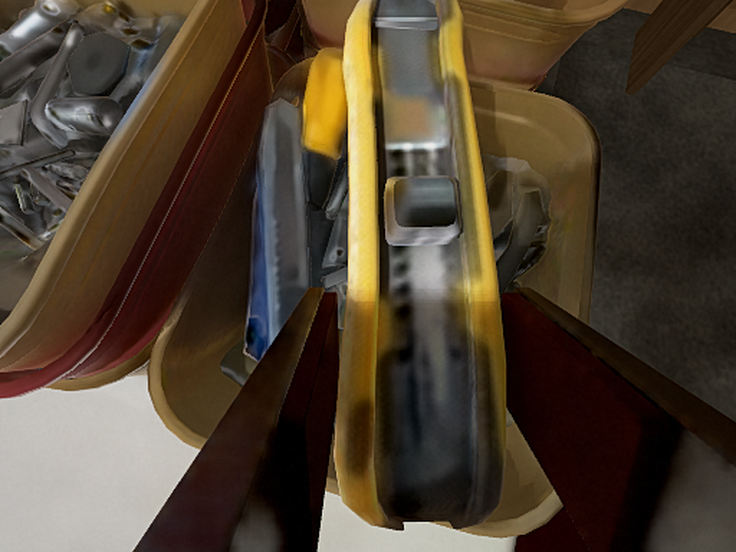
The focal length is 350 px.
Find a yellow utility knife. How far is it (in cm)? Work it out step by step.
Location: (446, 407)
Opposite edges: (347, 265), (495, 265)
Size in the image = 495 − 347 = 148 px
Physical size ≈ 3.2 cm
Distance = focal length × physical size ÷ size in the image = 350 × 3.2 ÷ 148 = 7.6 cm
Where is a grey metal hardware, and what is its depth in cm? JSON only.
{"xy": [38, 115], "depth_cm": 16.0}
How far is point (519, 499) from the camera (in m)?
0.128
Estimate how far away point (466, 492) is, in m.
0.068
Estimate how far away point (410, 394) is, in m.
0.073
